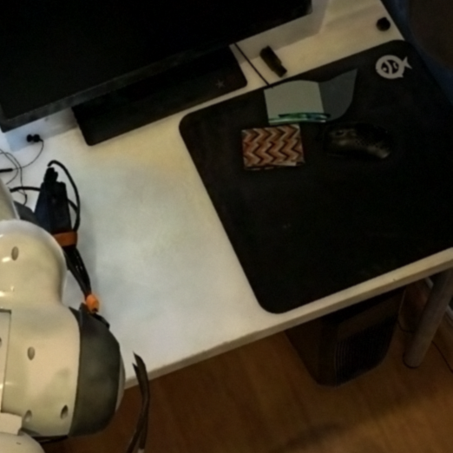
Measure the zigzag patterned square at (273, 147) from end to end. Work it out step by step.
Real size: about 10.0 cm
Edges: (243, 151), (301, 144)
Size in the image = sqrt((301 - 243)^2 + (151 - 144)^2) = 58 px
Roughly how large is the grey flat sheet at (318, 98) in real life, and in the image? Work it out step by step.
Real size: about 14.8 cm
Edges: (267, 109), (353, 92)
Size in the image = sqrt((353 - 267)^2 + (109 - 92)^2) = 88 px
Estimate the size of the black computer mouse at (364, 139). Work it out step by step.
Real size: about 11.6 cm
Edges: (322, 136), (392, 142)
Size in the image = sqrt((392 - 322)^2 + (142 - 136)^2) = 70 px
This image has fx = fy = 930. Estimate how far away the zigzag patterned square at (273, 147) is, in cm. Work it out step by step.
Depth = focal length * real size / size in the image = 930 * 10.0 / 58 = 160.3 cm
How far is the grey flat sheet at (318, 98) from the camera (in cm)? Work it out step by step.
Depth = focal length * real size / size in the image = 930 * 14.8 / 88 = 156.4 cm
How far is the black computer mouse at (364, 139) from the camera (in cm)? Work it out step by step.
Depth = focal length * real size / size in the image = 930 * 11.6 / 70 = 154.1 cm
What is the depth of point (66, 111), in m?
1.666
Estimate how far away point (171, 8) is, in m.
1.491
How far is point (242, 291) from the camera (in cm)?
148.4
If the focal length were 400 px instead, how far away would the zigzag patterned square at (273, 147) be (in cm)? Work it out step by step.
Depth = focal length * real size / size in the image = 400 * 10.0 / 58 = 69.0 cm
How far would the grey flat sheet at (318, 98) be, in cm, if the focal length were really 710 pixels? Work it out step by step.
Depth = focal length * real size / size in the image = 710 * 14.8 / 88 = 119.4 cm
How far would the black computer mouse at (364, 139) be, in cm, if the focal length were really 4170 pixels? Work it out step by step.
Depth = focal length * real size / size in the image = 4170 * 11.6 / 70 = 691.0 cm
